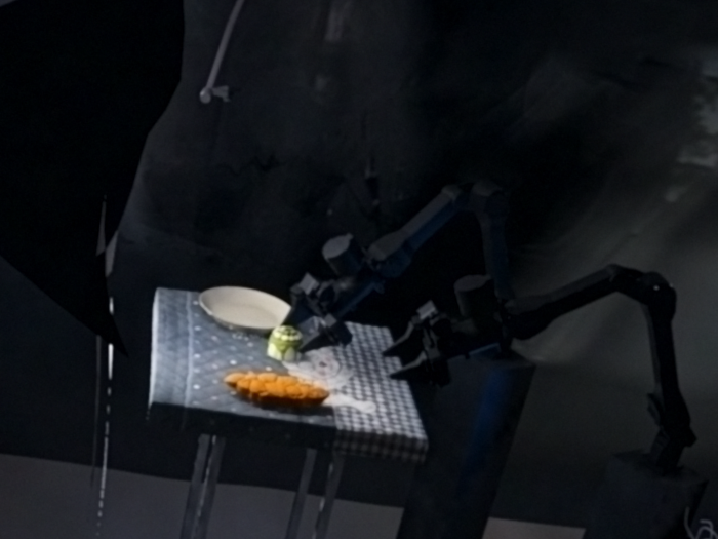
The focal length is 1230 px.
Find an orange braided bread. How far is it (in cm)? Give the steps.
Position in the image: (273, 392)
Endpoints: (224, 382), (327, 398)
Span in pixels = √((327 - 224)² + (398 - 382)²) = 104 px
Real span ≈ 18.5 cm
Depth = focal length × real span / span in pixels = 1230 × 18.5 / 104 = 218.8 cm
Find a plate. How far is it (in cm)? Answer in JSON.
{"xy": [266, 318], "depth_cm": 255.7}
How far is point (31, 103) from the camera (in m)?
2.181
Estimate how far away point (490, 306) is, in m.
2.146
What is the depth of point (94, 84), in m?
2.230
